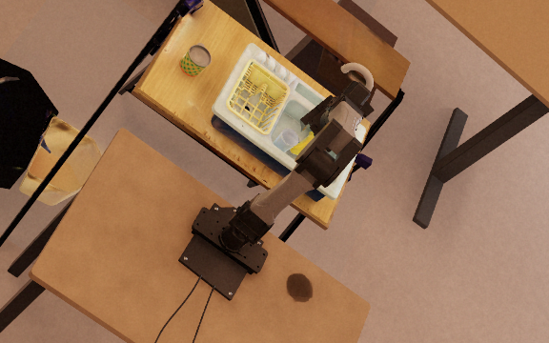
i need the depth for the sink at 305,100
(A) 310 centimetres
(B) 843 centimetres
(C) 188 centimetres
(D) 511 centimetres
A
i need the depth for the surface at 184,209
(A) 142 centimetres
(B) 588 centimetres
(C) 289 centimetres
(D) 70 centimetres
C
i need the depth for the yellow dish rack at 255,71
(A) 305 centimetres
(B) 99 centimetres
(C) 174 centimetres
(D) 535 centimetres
A
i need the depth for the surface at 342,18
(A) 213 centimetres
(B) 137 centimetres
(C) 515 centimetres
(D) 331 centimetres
D
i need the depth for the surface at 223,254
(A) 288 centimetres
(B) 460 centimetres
A
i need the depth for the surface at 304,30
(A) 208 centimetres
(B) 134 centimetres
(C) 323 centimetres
C
